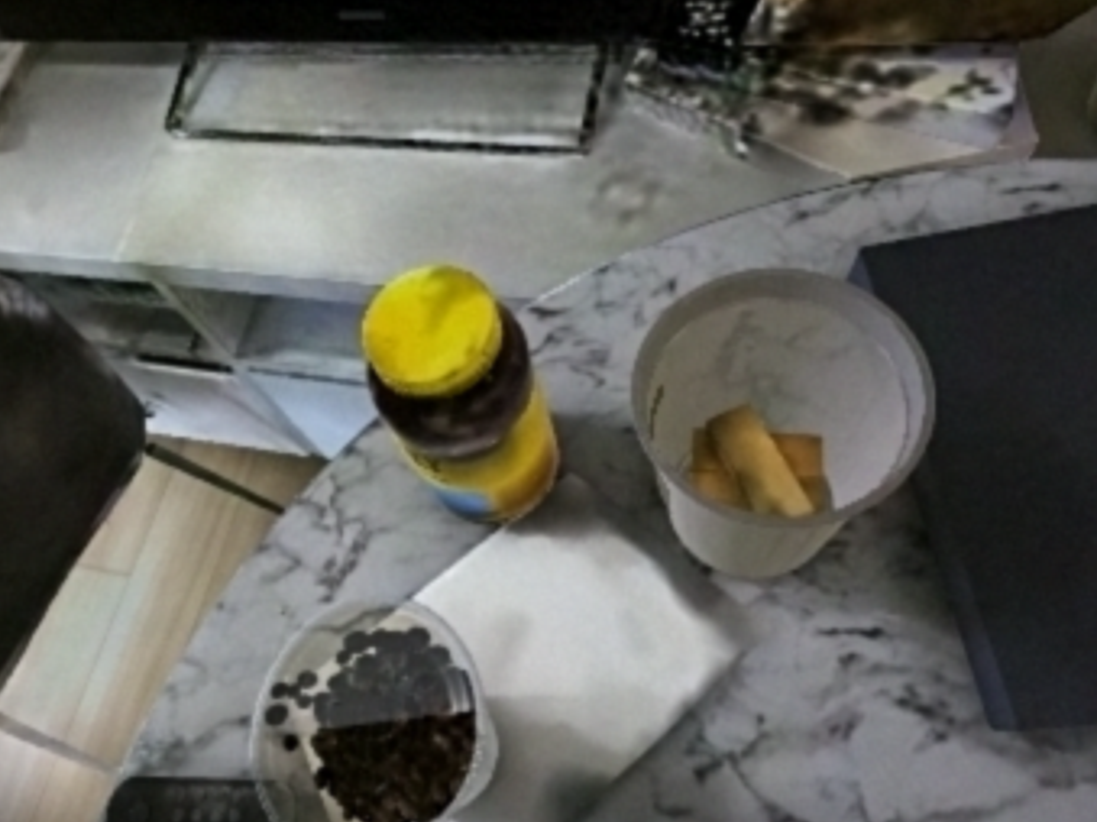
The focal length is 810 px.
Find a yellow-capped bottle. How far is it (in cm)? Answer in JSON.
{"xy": [499, 470], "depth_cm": 41.1}
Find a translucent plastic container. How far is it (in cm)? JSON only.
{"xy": [687, 367], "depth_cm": 39.6}
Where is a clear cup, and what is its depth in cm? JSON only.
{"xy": [406, 690], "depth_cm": 32.5}
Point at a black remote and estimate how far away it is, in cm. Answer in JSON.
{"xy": [163, 804], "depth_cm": 43.7}
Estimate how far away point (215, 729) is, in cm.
46.4
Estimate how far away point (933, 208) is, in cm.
50.4
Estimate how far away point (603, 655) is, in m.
0.432
